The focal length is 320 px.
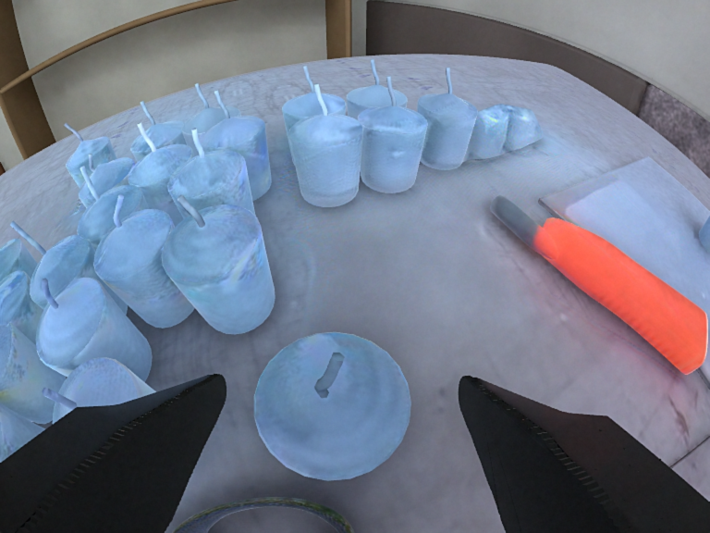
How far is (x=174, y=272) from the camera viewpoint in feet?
0.314

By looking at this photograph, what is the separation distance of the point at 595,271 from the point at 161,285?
190mm

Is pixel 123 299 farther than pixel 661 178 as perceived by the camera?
No

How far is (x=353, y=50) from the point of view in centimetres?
132.1

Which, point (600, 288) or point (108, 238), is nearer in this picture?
point (108, 238)

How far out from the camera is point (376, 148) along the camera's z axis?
0.520 ft

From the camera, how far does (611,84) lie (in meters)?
0.399

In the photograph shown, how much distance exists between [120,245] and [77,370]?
47mm

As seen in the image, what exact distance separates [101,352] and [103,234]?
5.4cm

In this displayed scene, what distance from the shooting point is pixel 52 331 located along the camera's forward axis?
73 millimetres

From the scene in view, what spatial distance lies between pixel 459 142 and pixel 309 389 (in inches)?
6.66

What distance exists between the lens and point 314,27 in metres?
1.179

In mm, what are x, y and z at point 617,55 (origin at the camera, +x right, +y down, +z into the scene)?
(480, -387, 362)

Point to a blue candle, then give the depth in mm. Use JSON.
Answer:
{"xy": [353, 390], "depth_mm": 68}

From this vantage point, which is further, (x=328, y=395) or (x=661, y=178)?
(x=661, y=178)

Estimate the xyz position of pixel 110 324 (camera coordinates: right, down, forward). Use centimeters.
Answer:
(-8.4, 2.0, 8.8)

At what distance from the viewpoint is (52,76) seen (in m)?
0.800

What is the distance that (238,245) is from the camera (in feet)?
0.332
